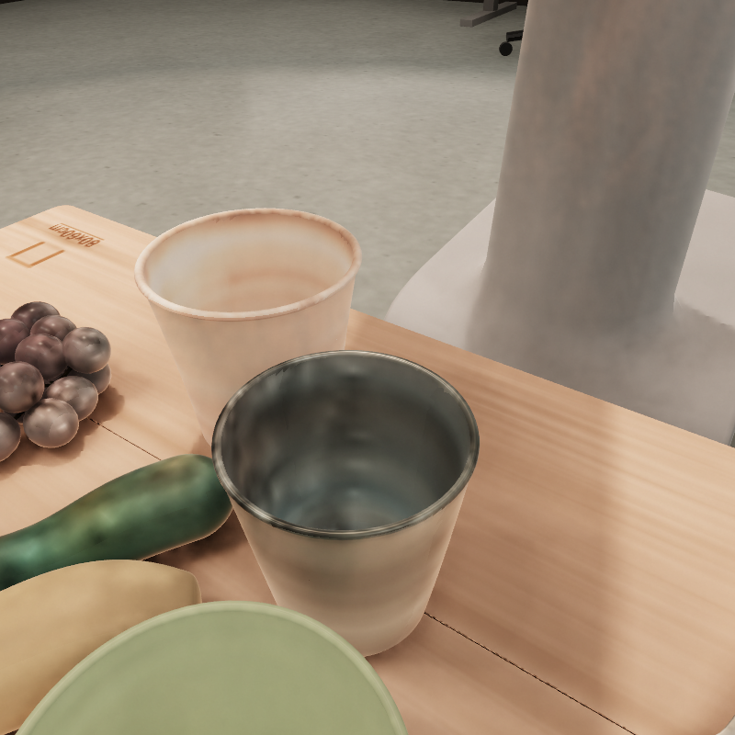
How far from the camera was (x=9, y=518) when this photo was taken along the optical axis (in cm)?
27.0

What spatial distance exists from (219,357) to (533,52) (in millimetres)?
384

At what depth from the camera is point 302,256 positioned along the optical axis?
0.302 metres

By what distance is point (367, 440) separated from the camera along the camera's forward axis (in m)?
0.241

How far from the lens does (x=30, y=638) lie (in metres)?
0.188

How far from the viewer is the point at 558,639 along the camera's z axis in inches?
8.99

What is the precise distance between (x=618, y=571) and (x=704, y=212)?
723 mm

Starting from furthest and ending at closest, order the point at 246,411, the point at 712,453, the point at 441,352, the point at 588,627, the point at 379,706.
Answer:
1. the point at 441,352
2. the point at 712,453
3. the point at 588,627
4. the point at 246,411
5. the point at 379,706

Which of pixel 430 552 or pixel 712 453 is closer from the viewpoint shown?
pixel 430 552

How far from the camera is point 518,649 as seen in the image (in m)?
0.226

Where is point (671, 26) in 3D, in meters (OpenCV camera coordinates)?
(0.200, -0.225, 0.422)

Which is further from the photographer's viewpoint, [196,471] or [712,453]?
[712,453]

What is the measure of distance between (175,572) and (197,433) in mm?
102

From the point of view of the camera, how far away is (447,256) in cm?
75.2

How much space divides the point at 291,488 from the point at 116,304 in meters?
0.223

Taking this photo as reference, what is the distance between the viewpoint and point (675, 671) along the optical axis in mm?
220

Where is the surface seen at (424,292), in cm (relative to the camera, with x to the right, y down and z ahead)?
(6.1, -8.2, 70.5)
